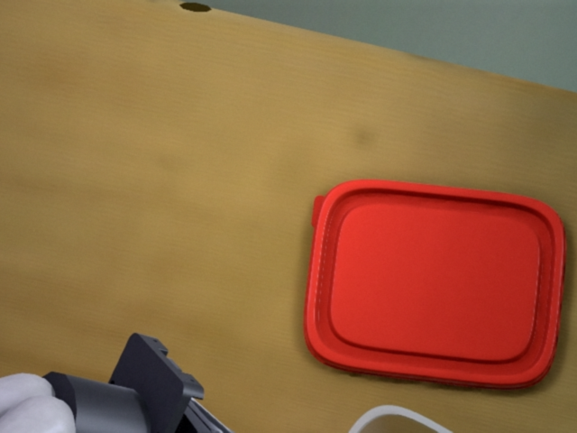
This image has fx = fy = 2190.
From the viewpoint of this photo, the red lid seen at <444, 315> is 4 ft away.
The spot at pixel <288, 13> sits 6 ft from the camera.
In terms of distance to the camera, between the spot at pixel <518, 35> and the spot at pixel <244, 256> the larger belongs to the spot at pixel <518, 35>.
